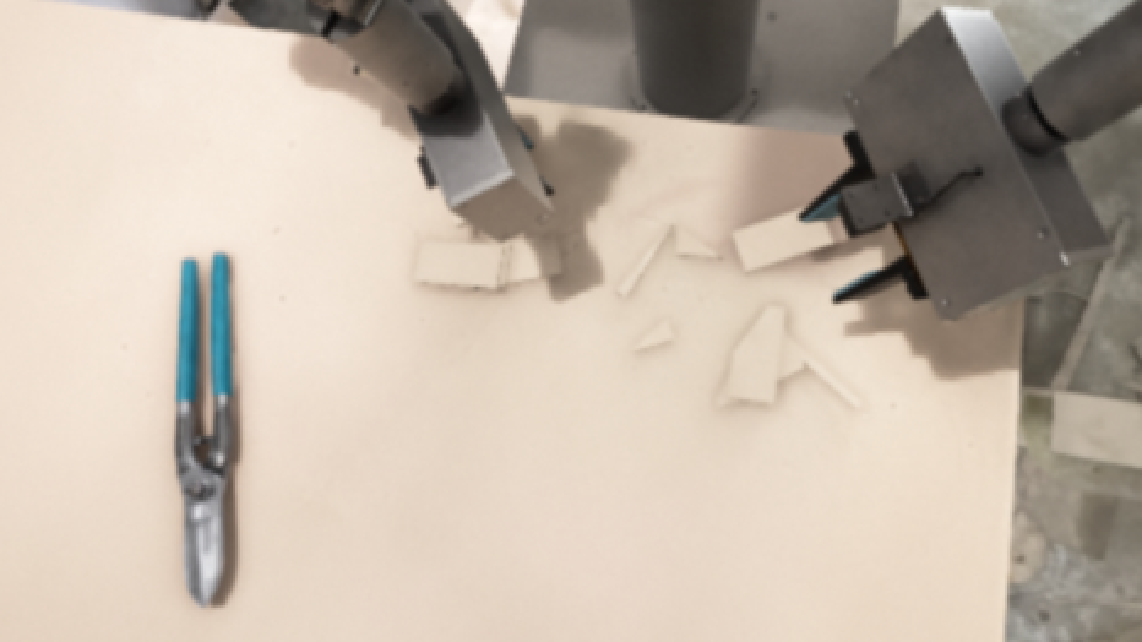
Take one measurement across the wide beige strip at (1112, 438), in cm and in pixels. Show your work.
Real span ≈ 11.0 cm
Edge pixels: (1108, 462), (1119, 399)
Span in pixels = √((1119 − 1108)² + (462 − 399)²) = 64 px
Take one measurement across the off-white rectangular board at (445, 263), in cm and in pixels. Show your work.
Real span ≈ 7.1 cm
Edge pixels: (416, 261), (499, 267)
Span in pixels = √((499 − 416)² + (267 − 261)²) = 83 px
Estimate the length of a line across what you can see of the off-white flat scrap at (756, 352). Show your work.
Real span ≈ 6.9 cm
Edge pixels: (750, 401), (762, 311)
Span in pixels = √((762 − 750)² + (401 − 311)²) = 91 px
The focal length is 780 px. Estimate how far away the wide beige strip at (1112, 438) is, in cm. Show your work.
Depth = focal length × real span / span in pixels = 780 × 11.0 / 64 = 134.1 cm
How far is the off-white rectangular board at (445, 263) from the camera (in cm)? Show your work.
Depth = focal length × real span / span in pixels = 780 × 7.1 / 83 = 66.7 cm
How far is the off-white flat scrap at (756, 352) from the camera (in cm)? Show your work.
Depth = focal length × real span / span in pixels = 780 × 6.9 / 91 = 59.1 cm
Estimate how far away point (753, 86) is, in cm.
107.7
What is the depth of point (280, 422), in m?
0.628
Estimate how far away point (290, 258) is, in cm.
66.6
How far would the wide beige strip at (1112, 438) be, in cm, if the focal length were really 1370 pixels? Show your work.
Depth = focal length × real span / span in pixels = 1370 × 11.0 / 64 = 235.5 cm
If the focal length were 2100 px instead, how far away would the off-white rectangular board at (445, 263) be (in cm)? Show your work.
Depth = focal length × real span / span in pixels = 2100 × 7.1 / 83 = 179.6 cm
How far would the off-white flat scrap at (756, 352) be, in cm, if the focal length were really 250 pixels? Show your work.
Depth = focal length × real span / span in pixels = 250 × 6.9 / 91 = 19.0 cm
